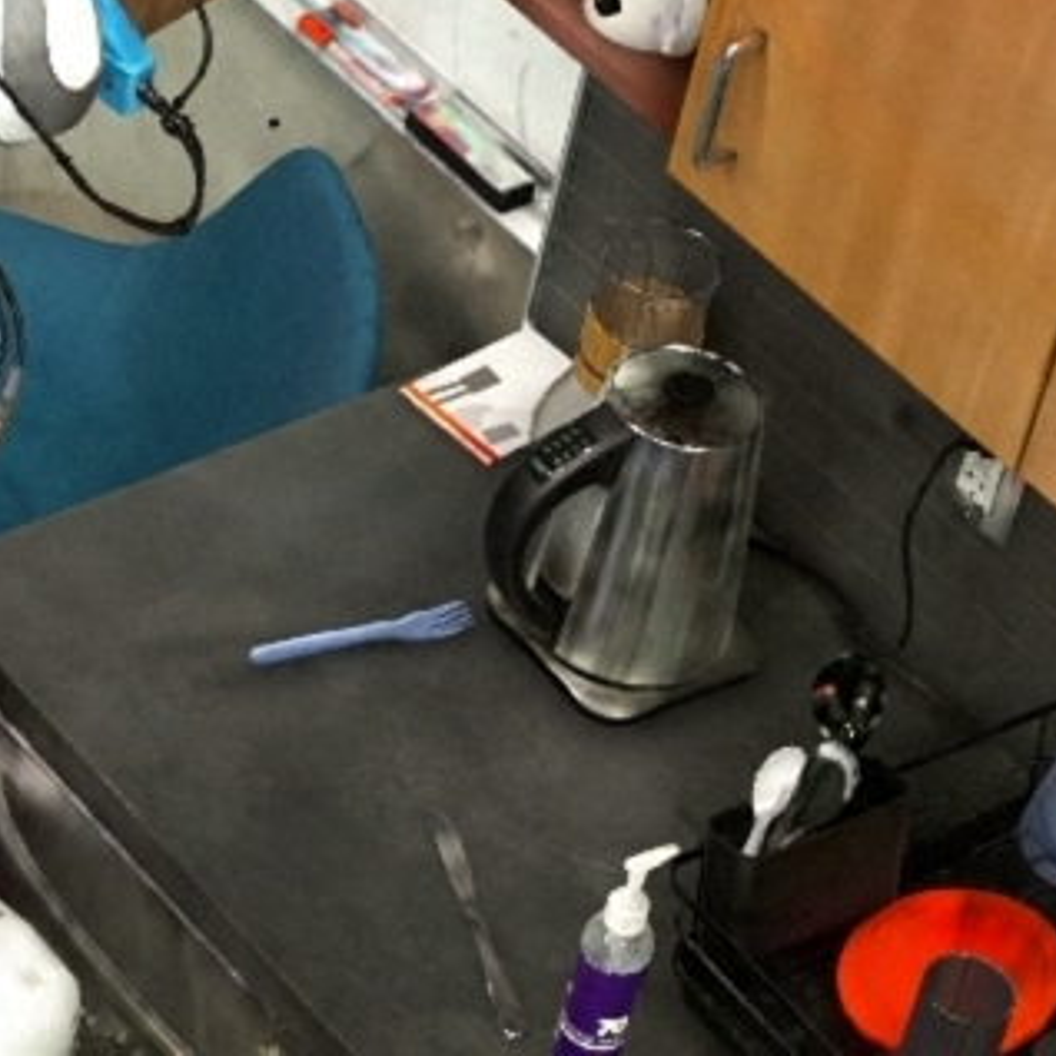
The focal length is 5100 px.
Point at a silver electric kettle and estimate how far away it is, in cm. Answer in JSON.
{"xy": [659, 602], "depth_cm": 366.9}
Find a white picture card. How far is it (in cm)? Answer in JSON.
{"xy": [489, 430], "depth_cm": 393.9}
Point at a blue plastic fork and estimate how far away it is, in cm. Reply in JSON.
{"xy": [356, 635], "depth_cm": 372.7}
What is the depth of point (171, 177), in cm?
472.5
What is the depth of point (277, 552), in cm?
379.2
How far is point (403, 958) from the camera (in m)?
3.491
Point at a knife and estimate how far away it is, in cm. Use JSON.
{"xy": [499, 997], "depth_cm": 347.2}
